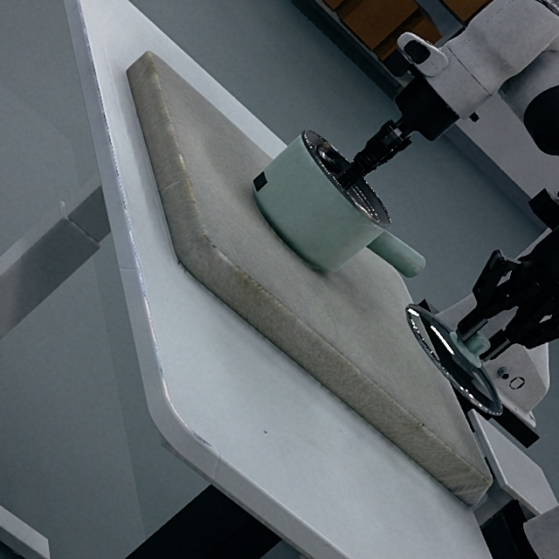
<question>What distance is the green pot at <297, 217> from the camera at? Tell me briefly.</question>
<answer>2.39 m or so.</answer>
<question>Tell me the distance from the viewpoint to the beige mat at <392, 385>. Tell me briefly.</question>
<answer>About 2.34 m.</answer>
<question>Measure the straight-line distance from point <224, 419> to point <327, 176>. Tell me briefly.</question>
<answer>Somewhere around 0.53 m.</answer>
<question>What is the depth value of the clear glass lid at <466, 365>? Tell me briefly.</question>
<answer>Around 2.18 m.</answer>
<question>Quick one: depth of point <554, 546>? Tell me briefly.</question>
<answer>The camera is 2.43 m from point <554, 546>.</answer>
